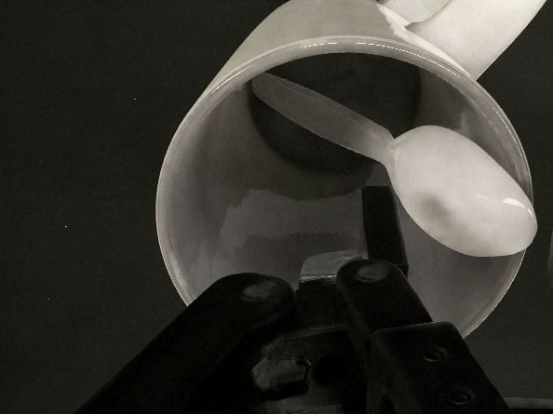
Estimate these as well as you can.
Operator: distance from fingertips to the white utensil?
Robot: Approx. 10 millimeters.
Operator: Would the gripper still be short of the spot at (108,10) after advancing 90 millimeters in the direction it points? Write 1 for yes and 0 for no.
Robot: 1
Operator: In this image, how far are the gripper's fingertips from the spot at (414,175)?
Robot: Approx. 23 millimeters.
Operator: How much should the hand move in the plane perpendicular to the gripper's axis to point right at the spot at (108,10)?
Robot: Left by 108 millimeters, then up by 22 millimeters.
